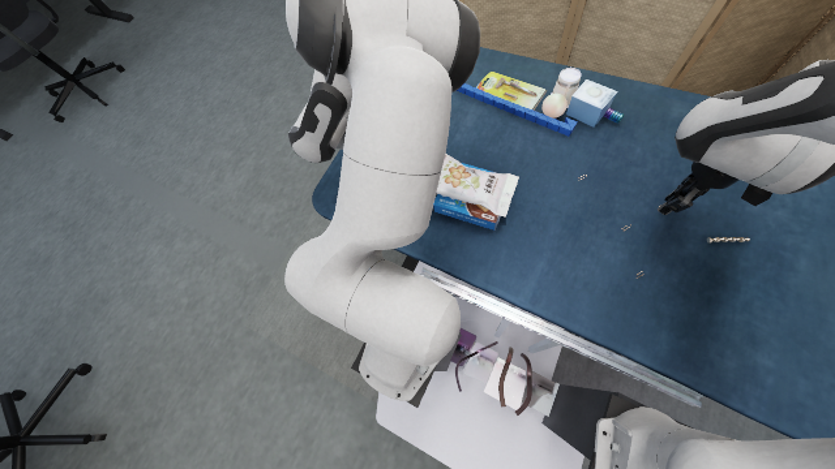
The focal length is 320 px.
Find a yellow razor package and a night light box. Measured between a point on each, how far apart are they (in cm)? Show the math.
Yellow razor package: at (529, 98), depth ≈ 95.2 cm
Night light box: at (598, 102), depth ≈ 83.1 cm
Difference across the image ≈ 14.9 cm
Depth difference = 95.2 - 83.1 = 12.1 cm
Total distance = sqrt(difference across the image^2 + depth difference^2) = sqrt(14.9^2 + 12.1^2) = 19.2 cm
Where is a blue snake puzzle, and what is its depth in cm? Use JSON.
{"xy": [492, 99], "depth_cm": 94.6}
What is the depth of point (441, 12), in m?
0.341
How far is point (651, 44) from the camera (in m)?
1.269
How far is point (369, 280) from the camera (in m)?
0.398
